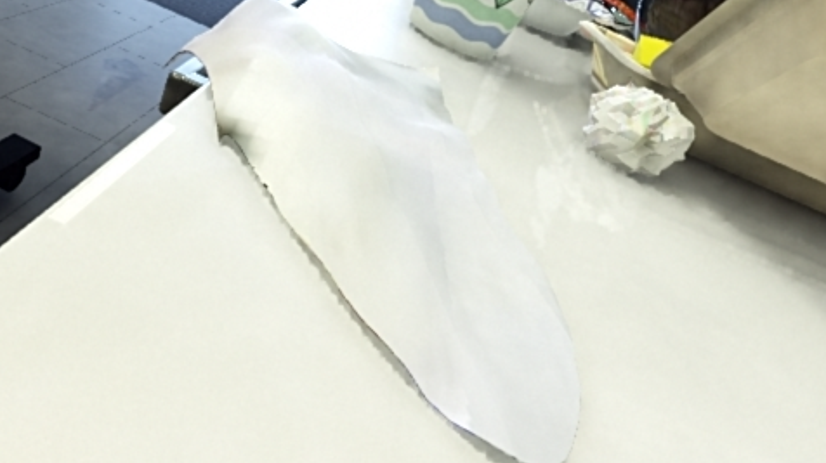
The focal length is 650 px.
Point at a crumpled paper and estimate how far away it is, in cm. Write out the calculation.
Position in the image: (646, 139)
Endpoints: (590, 106), (683, 153)
Size in the image = sqrt((683 - 590)**2 + (153 - 106)**2) = 104 px
True size ~ 4.8 cm
Distance = focal length * true size / size in the image = 650 * 4.8 / 104 = 30.0 cm
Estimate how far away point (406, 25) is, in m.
0.40
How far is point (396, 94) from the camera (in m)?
0.27
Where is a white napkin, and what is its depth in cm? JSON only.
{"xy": [391, 172], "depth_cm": 19.8}
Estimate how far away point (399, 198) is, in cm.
18.8
